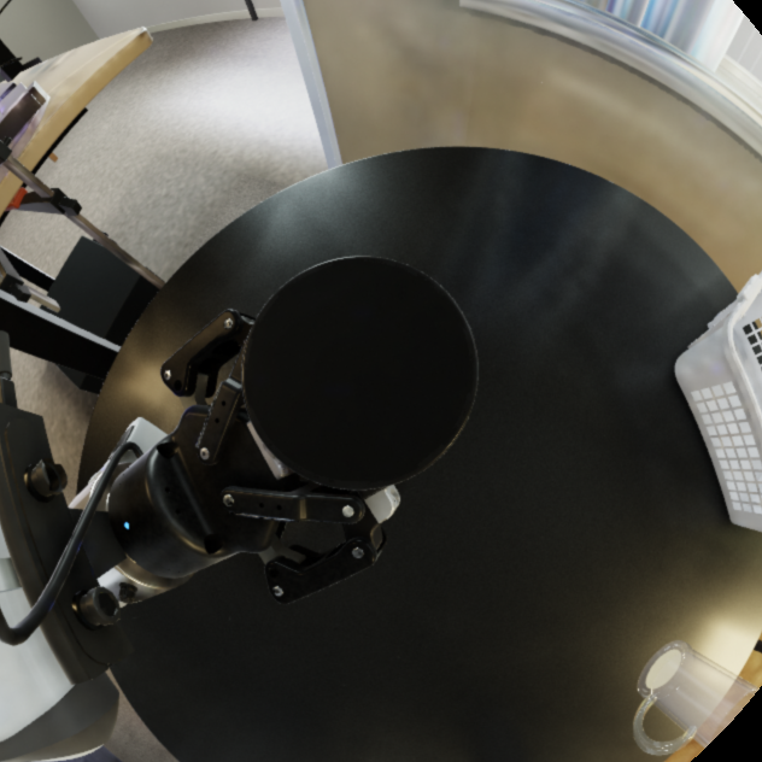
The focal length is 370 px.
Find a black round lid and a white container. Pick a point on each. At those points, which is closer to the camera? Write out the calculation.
Black round lid: pixel (334, 362), depth ~ 12.2 cm
White container: pixel (736, 381), depth ~ 20.1 cm
Compare the depths: 12.2 < 20.1
Answer: black round lid
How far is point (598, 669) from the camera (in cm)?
23.3
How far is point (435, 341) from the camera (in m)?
0.12
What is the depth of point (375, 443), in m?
0.11
